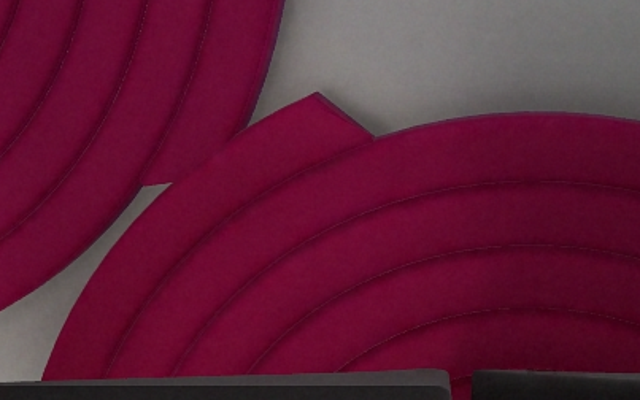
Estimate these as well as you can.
Pixel (515,270) sits 113 mm from the camera.
The 3D distance between pixel (578,296) and pixel (129,199) comes to 54 mm.
Measured point to point, pixel (515,270) and pixel (153,232) are 42 mm apart.
